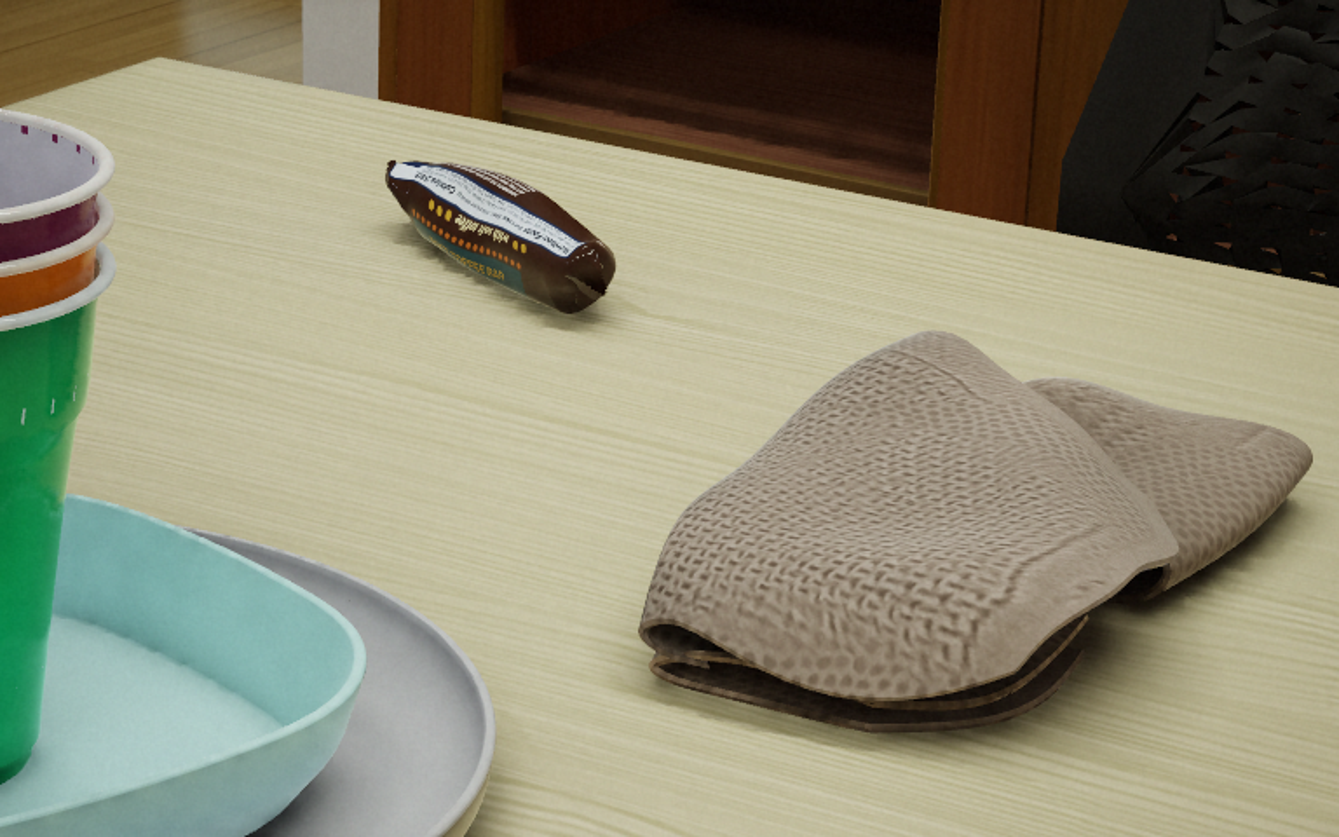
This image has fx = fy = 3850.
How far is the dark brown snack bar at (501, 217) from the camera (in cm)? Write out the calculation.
Physical size ≈ 3.5 cm
Opposite edges: (475, 272), (520, 181)
Apparent size = √((520 - 475)² + (272 - 181)²) = 102 px
Distance from the camera = focal length × physical size / apparent size = 3850 × 3.5 / 102 = 132.1 cm
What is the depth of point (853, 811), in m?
0.903
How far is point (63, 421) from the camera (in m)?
0.843
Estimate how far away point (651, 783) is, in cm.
91.2
